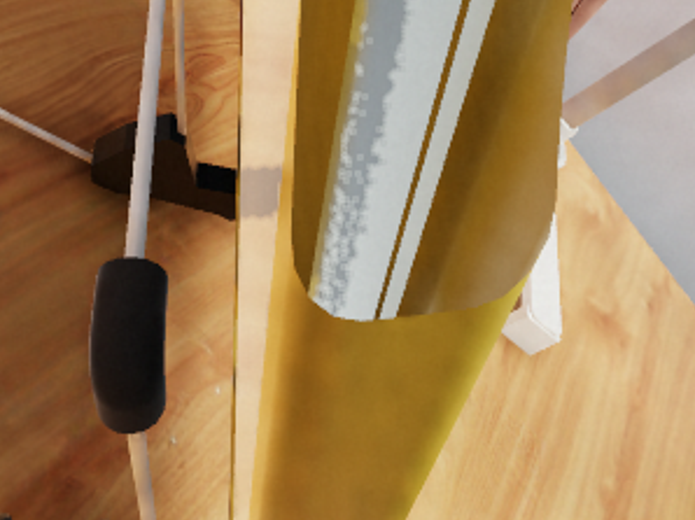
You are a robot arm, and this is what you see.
Camera distance of the point at <369, 110>? Roughly is fine. Reply in plain English.
=> By my estimate, the point at <369, 110> is 0.03m from the camera.
Please report the distance between the lens and the wire stand at <124, 339>. Roughly is fine. Reply in plain English.
=> The z-distance from the camera to the wire stand at <124, 339> is 0.12m.
Is the point at <614, 12> farther from the camera than the point at <651, 420>, or is it the other way around? Reply in plain English.
=> Between the point at <651, 420> and the point at <614, 12>, the one that lies farther from the camera is the point at <614, 12>.
Calculate the distance from the wire stand at <124, 339> to the clothes rack at <668, 52>. Roughly is fine. Reply in plain English.
=> The clothes rack at <668, 52> lies at a distance from the wire stand at <124, 339> of about 0.50m.
Order the clothes rack at <668, 52> and the point at <595, 269> by distance to the camera: which is closest? Reply in plain English.
=> For the clothes rack at <668, 52> versus the point at <595, 269>, closer to the camera is the clothes rack at <668, 52>.
Distance of the point at <229, 85> from the lens? Roughly is fine. Reply in plain English.
=> The point at <229, 85> appears at a camera distance of 0.42m.
